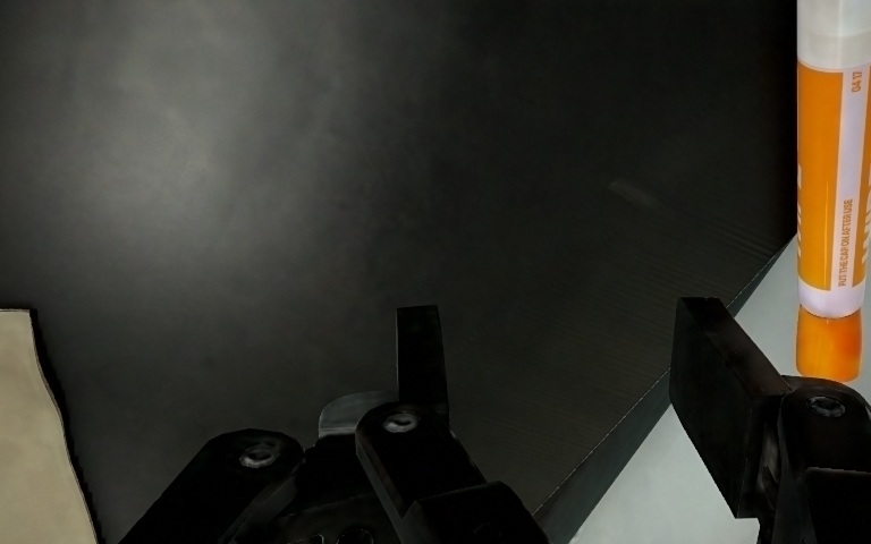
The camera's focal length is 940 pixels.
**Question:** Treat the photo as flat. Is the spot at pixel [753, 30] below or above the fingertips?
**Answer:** The spot at pixel [753, 30] appears above the fingertips in the photo.

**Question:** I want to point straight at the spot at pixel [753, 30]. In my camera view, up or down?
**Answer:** Move the hand up.

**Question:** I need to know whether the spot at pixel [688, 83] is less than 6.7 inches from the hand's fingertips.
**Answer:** Yes

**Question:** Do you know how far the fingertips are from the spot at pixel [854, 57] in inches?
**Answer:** The gap is 3.7 inches.

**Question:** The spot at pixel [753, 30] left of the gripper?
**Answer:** No

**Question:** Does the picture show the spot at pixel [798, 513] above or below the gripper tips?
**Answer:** The spot at pixel [798, 513] appears below the gripper tips in the picture.

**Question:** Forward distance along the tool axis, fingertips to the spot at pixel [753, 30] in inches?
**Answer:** About 2.4 inches, forward only.

